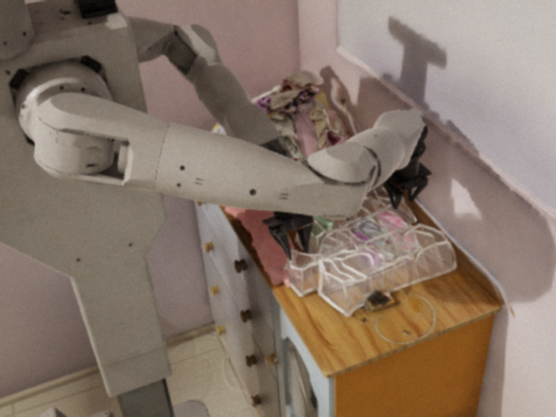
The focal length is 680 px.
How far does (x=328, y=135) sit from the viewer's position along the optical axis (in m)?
1.914

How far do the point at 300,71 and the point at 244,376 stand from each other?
42.36 inches

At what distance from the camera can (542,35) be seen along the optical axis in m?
1.210

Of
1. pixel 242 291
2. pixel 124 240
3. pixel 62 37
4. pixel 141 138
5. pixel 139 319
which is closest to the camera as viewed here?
pixel 141 138

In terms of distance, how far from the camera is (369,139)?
1.258 meters

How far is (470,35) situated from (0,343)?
1.912 m

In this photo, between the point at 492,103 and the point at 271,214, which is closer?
the point at 492,103

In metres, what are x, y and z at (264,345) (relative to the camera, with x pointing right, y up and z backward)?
(-0.040, -0.392, -1.962)

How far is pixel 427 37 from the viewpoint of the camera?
1.554m

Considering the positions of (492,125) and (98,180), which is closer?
(98,180)

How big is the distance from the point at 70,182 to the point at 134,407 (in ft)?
2.278

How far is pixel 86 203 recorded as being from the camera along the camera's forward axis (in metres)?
1.303

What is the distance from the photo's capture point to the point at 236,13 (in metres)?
2.126

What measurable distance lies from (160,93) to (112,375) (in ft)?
3.114

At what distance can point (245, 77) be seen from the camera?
225.9 centimetres

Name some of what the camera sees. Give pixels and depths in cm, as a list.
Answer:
- dresser bottom drawer (231, 339): 243.9 cm
- clear organizer (384, 267): 156.5 cm
- cream garment (320, 122): 193.5 cm

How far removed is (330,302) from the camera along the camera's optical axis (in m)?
1.580

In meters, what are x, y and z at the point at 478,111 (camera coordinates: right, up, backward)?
(0.430, 0.208, -1.451)
